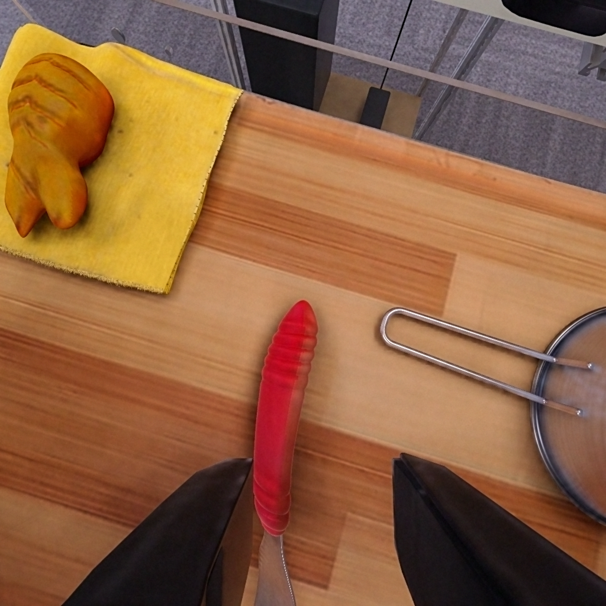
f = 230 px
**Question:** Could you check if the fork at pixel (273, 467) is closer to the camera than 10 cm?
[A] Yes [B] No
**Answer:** A

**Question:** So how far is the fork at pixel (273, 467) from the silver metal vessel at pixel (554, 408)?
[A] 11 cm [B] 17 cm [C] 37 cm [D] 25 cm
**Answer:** A

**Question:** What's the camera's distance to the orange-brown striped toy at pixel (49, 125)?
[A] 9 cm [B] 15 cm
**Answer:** A

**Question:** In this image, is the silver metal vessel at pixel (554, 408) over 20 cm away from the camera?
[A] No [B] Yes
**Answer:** A

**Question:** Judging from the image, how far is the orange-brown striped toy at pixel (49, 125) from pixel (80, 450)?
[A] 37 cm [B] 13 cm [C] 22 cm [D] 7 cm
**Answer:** B

